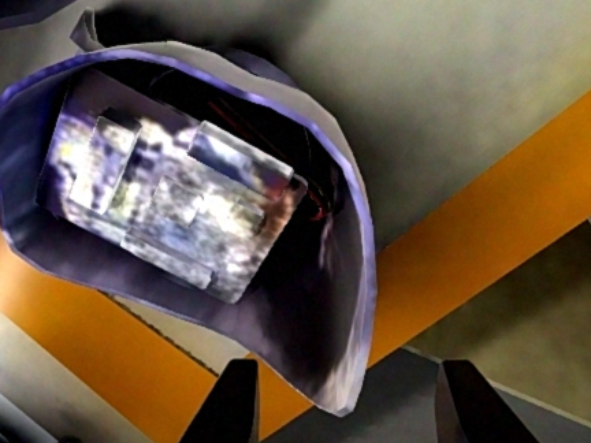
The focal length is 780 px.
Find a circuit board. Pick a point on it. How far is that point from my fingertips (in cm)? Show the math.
Where the fingertips would meet: pixel (347, 382), depth ≈ 11.8 cm
Circuit board: pixel (179, 198), depth ≈ 17.0 cm
Forward = object depth - fingertip depth = 17.0 - 11.8 = 5.2 cm
Right of the fingertips ≈ -3.3 cm
Down from the fingertips ≈ -3.1 cm
Distance = √(forward² + right² + down²) = √(5.2² + (-3.3)² + (-3.1)²) = 6.9 cm
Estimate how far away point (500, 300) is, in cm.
87.3
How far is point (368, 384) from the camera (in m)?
1.372
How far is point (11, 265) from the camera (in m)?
0.271
